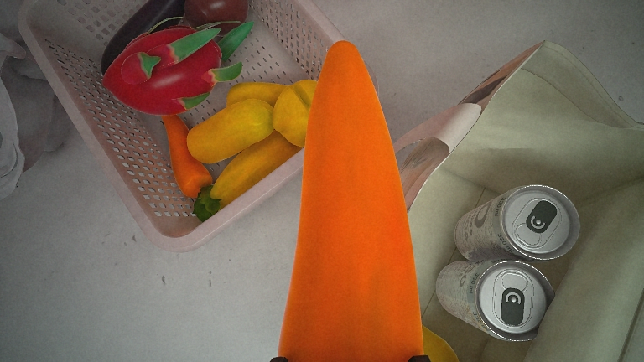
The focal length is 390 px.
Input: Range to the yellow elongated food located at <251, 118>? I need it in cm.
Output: 39.1cm
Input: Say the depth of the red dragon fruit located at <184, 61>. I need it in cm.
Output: 41.1cm
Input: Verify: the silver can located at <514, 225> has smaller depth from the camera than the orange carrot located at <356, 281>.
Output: No
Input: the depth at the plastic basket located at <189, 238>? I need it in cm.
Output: 35.0cm
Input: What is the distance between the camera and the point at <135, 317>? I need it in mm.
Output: 446mm
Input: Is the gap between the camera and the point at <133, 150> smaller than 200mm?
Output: No
